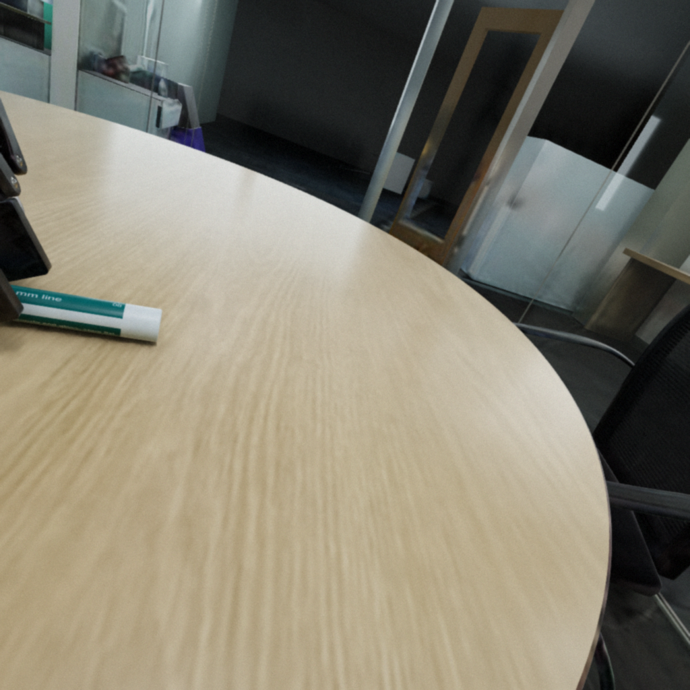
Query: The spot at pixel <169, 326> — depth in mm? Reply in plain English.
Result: The camera sees the spot at pixel <169, 326> at a depth of 254 mm.
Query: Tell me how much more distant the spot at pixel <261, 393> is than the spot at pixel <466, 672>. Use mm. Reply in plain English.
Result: From the viewpoint, the spot at pixel <261, 393> is farther than the spot at pixel <466, 672> by approximately 89 mm.
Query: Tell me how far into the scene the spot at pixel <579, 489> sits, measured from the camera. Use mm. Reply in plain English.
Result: From the look of it, the spot at pixel <579, 489> is 258 mm from the camera.
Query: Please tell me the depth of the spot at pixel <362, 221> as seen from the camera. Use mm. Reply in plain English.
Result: Relative to the camera, the spot at pixel <362, 221> sits at a depth of 749 mm.
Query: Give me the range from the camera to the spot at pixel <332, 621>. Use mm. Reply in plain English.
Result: The spot at pixel <332, 621> appears at a camera distance of 139 mm.
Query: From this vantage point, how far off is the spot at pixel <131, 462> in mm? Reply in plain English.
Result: In camera coordinates, the spot at pixel <131, 462> has a depth of 164 mm.
